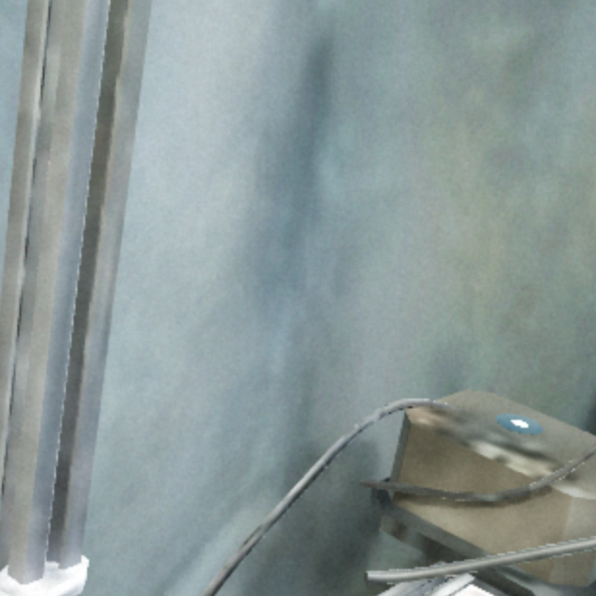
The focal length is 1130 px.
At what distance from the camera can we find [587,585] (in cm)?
51.5

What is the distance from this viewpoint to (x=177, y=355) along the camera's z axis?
44.7 cm

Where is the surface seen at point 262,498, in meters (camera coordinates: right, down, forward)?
(-0.018, 0.101, 0.566)

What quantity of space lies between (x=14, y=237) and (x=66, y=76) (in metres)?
0.042

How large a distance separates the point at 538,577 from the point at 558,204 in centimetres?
25.0

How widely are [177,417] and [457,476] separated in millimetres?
154

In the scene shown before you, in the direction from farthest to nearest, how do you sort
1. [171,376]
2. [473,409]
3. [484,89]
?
1. [484,89]
2. [473,409]
3. [171,376]

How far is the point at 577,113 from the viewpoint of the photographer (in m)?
0.663

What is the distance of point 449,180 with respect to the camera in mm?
643

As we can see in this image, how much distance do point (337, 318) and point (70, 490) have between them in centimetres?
31.8

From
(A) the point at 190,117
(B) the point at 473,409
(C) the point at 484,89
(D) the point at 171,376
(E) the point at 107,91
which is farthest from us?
(C) the point at 484,89

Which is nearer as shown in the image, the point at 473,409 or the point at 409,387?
the point at 473,409

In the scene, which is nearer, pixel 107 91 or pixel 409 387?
pixel 107 91

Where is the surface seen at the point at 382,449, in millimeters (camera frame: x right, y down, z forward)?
(50, 89, 658)

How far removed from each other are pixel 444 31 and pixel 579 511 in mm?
270

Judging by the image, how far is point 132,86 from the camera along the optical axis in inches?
10.40

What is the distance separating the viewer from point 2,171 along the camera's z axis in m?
0.317

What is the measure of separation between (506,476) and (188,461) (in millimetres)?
151

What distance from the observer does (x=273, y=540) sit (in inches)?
23.21

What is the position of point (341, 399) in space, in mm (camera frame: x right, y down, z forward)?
(24, 56, 614)

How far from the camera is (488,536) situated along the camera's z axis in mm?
530

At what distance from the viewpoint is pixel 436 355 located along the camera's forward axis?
2.188 ft

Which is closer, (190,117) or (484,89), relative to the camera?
(190,117)
